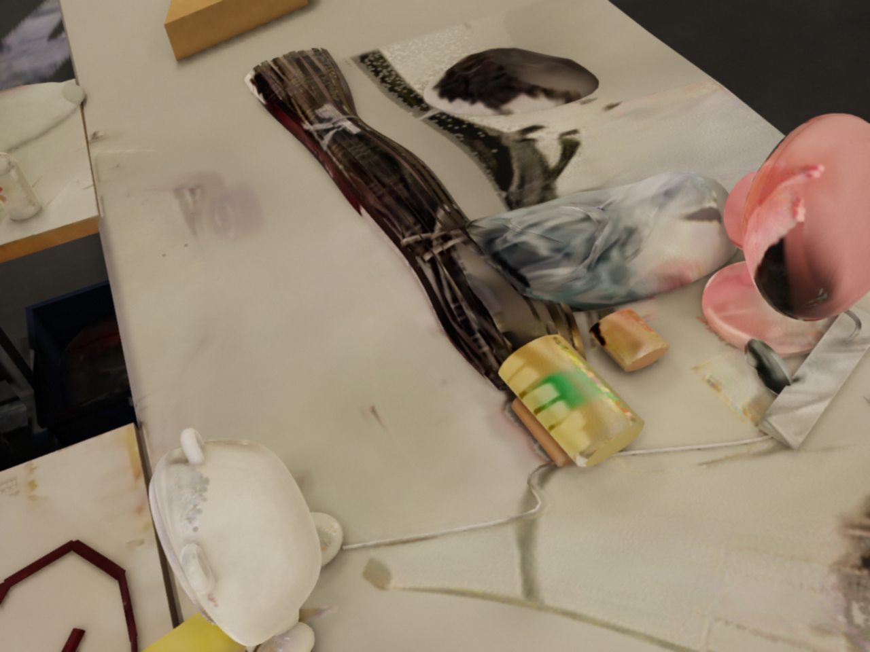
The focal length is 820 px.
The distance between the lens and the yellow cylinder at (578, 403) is 42.4 inches.
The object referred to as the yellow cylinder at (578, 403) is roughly 7.6 inches long.
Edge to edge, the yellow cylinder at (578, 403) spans 4.3 inches.
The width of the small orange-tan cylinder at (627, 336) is 3.8 inches.
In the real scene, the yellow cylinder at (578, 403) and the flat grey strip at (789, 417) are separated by 11.0 inches, point to point.
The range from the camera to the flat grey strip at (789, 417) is 42.4 inches.
